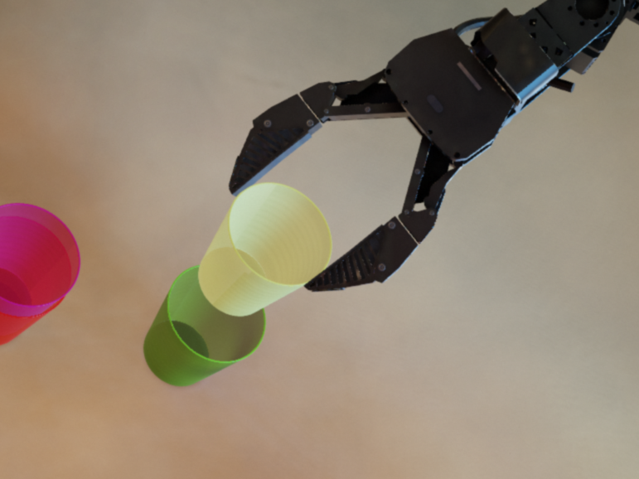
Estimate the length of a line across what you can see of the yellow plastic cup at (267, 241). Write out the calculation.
Actual span ≈ 10.0 cm
Edges: (202, 291), (316, 205)
Span in the image = √((316 − 202)² + (291 − 205)²) = 143 px
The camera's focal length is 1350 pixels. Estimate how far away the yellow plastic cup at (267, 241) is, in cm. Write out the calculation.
Depth = focal length × actual span ÷ span in the image = 1350 × 10.0 ÷ 143 = 94.4 cm
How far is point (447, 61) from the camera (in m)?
0.85
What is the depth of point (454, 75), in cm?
85.0
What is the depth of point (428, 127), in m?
0.85
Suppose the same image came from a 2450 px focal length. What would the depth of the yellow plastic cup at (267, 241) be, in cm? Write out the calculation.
Depth = focal length × actual span ÷ span in the image = 2450 × 10.0 ÷ 143 = 171.3 cm
